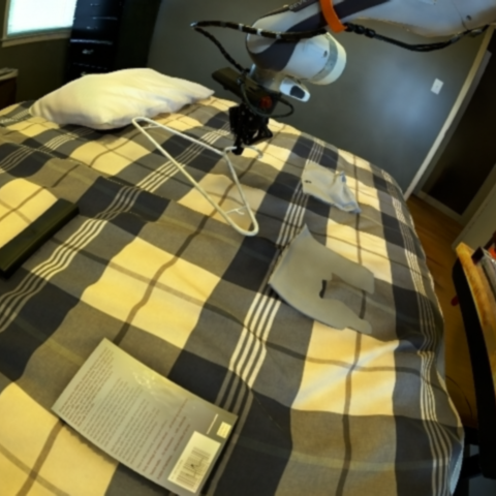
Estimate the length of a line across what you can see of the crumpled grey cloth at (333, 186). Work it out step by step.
Real size ≈ 15.1 cm
Edge pixels: (301, 176), (353, 193)
Size in the image = √((353 - 301)² + (193 - 176)²) = 55 px
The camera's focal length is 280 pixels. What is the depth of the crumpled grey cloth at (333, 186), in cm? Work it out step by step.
Depth = focal length · real size / size in the image = 280 · 15.1 / 55 = 76.9 cm
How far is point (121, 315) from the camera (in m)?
0.33
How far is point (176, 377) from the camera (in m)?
0.30
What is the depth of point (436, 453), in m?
0.26
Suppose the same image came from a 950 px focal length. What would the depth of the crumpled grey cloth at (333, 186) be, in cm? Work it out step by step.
Depth = focal length · real size / size in the image = 950 · 15.1 / 55 = 260.8 cm
